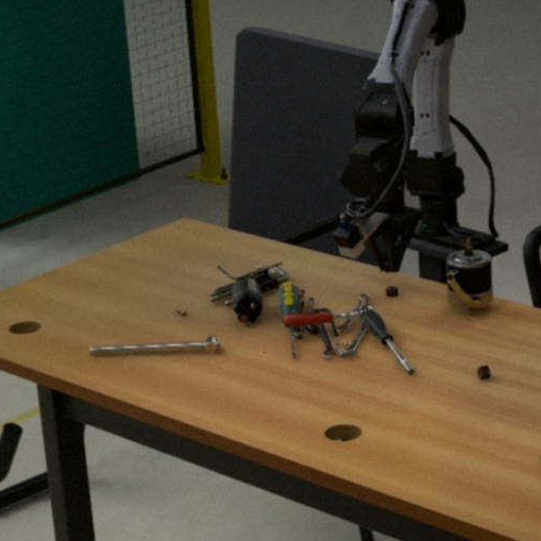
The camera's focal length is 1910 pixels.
Along the camera's viewing axis, the red handled ratchet wrench located at <355, 316> is 9ft out.
The depth of the surface at <408, 344> is 9ft.
A straight line from the surface at <318, 352> to the surface at <511, 385> would be 1ft long.
